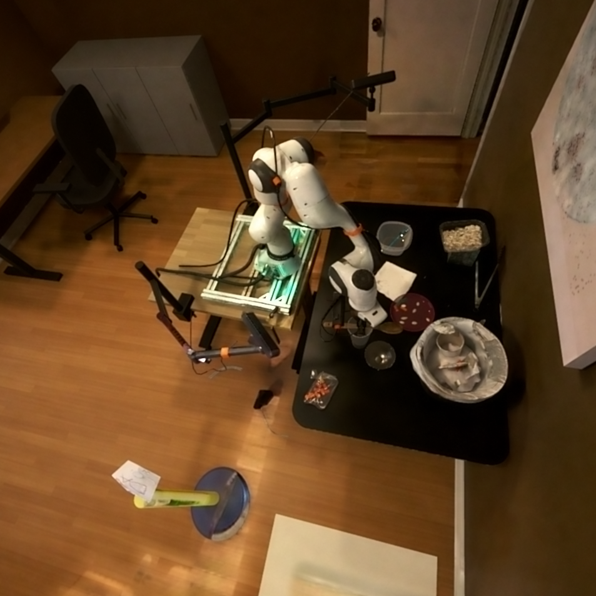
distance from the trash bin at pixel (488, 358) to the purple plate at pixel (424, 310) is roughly 1.3 feet
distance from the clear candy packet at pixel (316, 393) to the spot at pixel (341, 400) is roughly 0.3 feet
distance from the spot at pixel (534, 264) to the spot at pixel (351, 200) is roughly 6.0 feet
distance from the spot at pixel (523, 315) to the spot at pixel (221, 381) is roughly 5.6 feet
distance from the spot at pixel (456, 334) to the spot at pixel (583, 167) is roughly 2.0 feet
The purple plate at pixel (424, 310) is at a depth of 5.1 feet.
